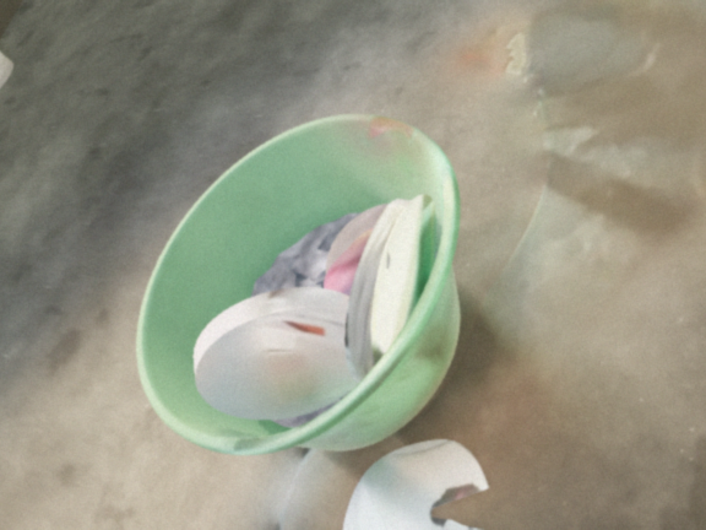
distance camera the white round disc at column 261, row 350
Measure in cm.
Answer:
about 73.9 cm
Out of pixel column 351, row 417 and pixel column 224, row 285, which one is the farther away?
Answer:
pixel column 224, row 285
How far from the camera would you say pixel column 390, row 244 is? Measure in cm.
Answer:
about 66.9 cm
Could you estimate how far the thin curved disc at column 358, row 295 is from the camera? Measure in cm.
Answer:
about 66.1 cm
